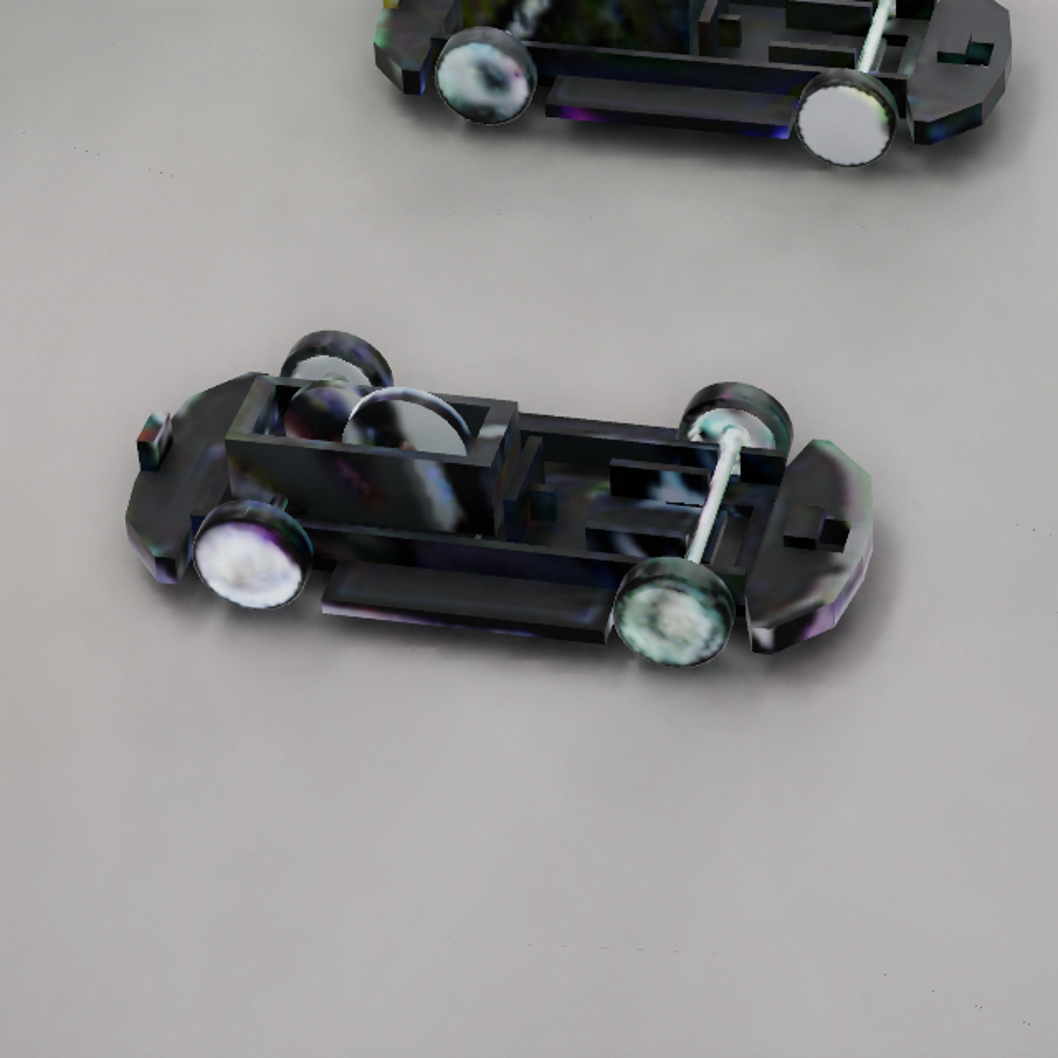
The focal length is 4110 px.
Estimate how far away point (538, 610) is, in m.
0.354
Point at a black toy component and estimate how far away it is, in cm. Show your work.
Pixel: (442, 462)
Opposite edges: (224, 441), (441, 530)
Size in pixels = √((441 − 224)² + (530 − 441)²) = 235 px
Actual size ≈ 2.0 cm
Depth = focal length × actual size ÷ size in pixels = 4110 × 2.0 ÷ 235 = 35.0 cm
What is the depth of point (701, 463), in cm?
36.8
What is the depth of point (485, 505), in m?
0.358
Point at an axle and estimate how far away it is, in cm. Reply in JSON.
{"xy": [845, 113], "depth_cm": 41.2}
